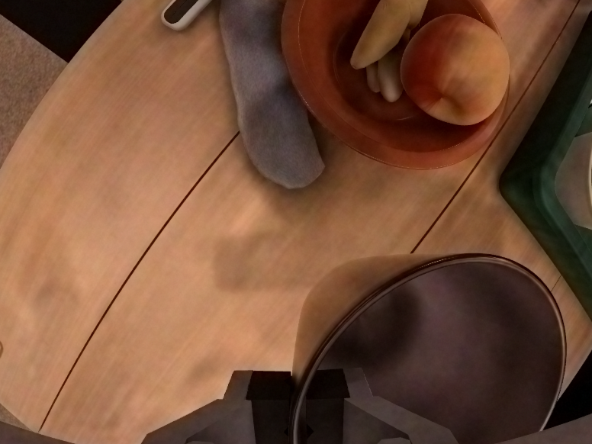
Q1. Compute the depth of the white long-handled brush @ (182,7) in camera coordinates. Answer in cm.
A1. 21.2

Q2. Compute the depth of the surface at (477,312) in camera coordinates. Answer in cm.
A2. 10.5

Q3. Compute the depth of the surface at (43,149) in camera coordinates. Answer in cm.
A3. 21.8

Q4. Compute the depth of the surface at (265,248) in camera coordinates. Answer in cm.
A4. 24.4

